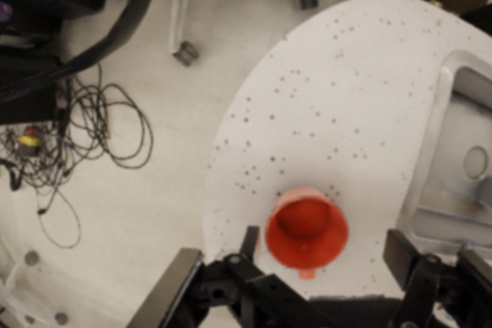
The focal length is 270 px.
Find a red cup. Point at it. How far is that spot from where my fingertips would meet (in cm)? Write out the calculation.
Where the fingertips would meet: pixel (322, 232), depth ≈ 16.7 cm
Red cup: pixel (320, 226), depth ≈ 21.8 cm
Forward = object depth - fingertip depth = 21.8 - 16.7 = 5.1 cm
Right of the fingertips ≈ 0.7 cm
Down from the fingertips ≈ 0.4 cm
Straight-line distance = sqrt(forward^2 + right^2 + down^2) = sqrt(5.1^2 + 0.7^2 + 0.4^2) = 5.2 cm
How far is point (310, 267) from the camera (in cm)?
18.9
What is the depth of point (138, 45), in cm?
67.6
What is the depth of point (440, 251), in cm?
22.9
